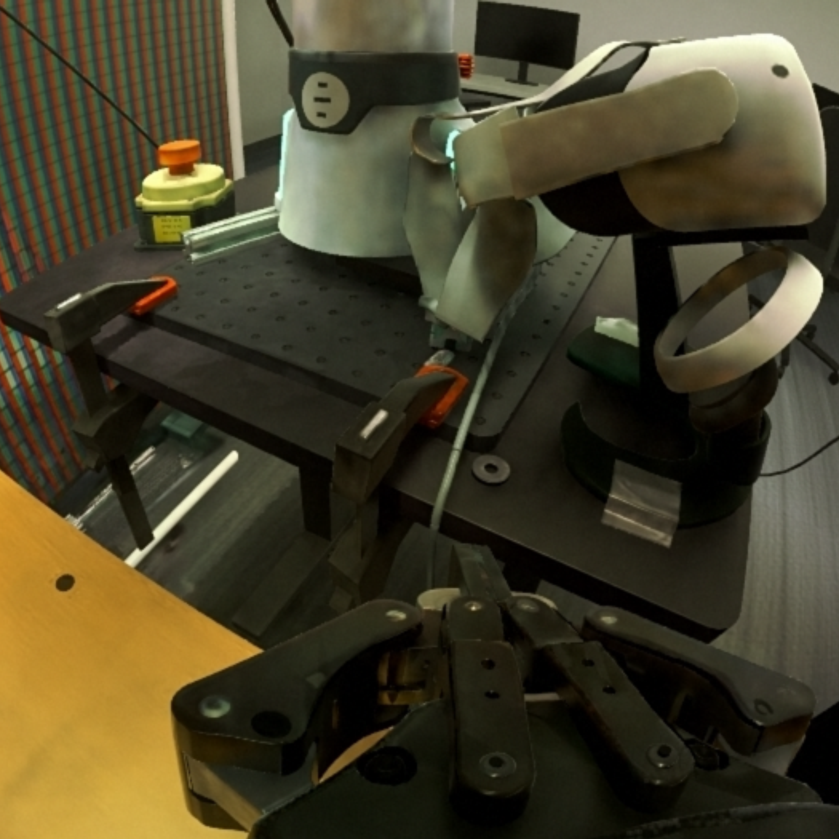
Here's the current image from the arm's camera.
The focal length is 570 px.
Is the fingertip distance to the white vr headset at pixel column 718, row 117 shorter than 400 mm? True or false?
True.
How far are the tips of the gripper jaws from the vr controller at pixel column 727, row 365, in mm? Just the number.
135
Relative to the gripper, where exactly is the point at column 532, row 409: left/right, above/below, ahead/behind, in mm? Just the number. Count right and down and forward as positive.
[+65, -29, +164]
